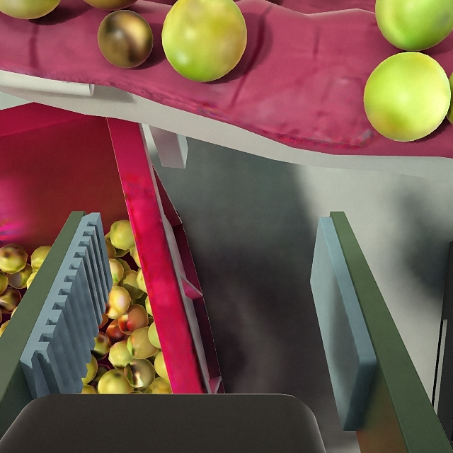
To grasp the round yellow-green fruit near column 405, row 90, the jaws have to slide right.
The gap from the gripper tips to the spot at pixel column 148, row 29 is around 0.111 metres.
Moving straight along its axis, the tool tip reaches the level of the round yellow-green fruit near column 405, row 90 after 0.076 metres.
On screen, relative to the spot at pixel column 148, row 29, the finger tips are lower.
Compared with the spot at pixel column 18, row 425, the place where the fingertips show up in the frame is higher.
